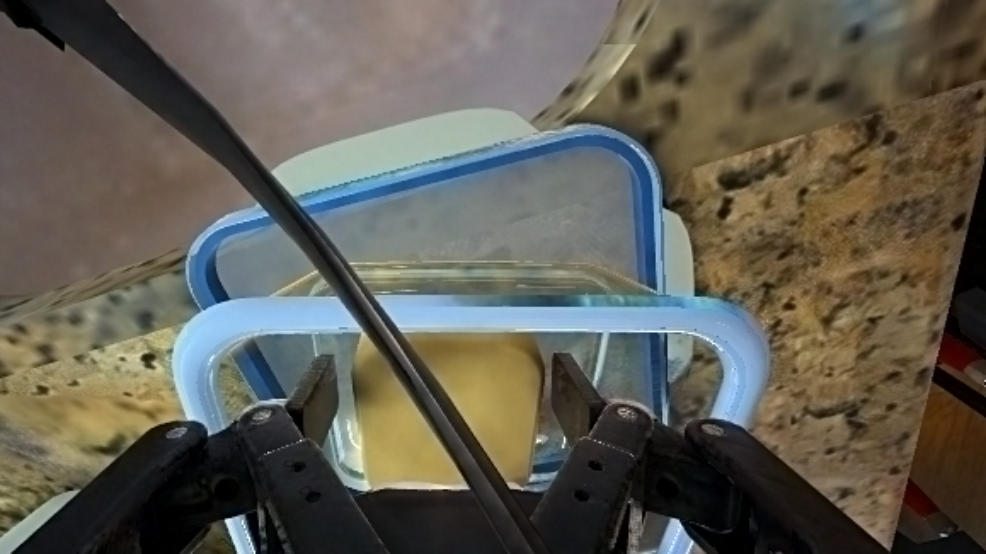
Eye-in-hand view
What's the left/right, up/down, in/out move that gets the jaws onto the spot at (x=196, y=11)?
20.2 cm to the left, then 20.9 cm up, then 20.2 cm forward
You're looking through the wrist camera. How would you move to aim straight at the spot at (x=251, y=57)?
16.4 cm to the left, then 17.5 cm up
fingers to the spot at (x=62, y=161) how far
33.1 cm
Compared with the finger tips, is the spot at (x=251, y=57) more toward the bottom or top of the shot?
top
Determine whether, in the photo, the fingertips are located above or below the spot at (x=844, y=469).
above
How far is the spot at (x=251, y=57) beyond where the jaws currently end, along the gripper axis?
21.1 cm
